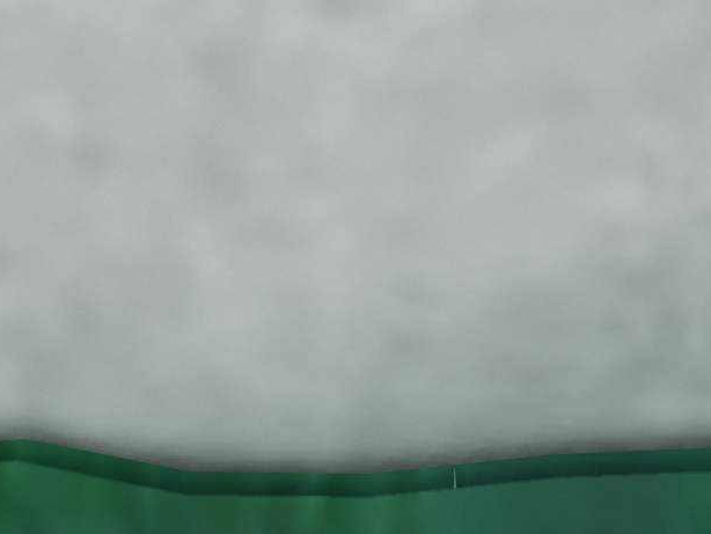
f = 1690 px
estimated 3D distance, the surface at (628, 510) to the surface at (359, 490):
1.1 centimetres
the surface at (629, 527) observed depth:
6.7 centimetres
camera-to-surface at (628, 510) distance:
6.7 centimetres
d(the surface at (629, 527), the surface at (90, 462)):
2.3 centimetres
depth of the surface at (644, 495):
6.7 centimetres
